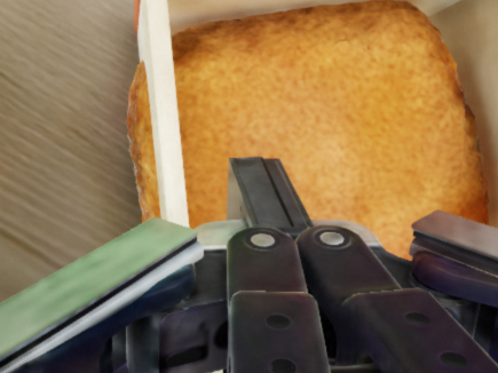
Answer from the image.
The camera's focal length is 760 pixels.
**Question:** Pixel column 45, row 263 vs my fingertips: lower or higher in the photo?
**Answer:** Pixel column 45, row 263 is lower in the photo.

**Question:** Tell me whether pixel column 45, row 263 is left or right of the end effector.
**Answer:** Confirmed: left.

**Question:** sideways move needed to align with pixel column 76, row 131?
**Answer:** 0.05 meters left.

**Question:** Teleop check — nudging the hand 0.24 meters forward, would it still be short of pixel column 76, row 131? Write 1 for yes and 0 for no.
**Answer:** 0

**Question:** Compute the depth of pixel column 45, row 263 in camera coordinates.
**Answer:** I'd estimate 0.28 meters.

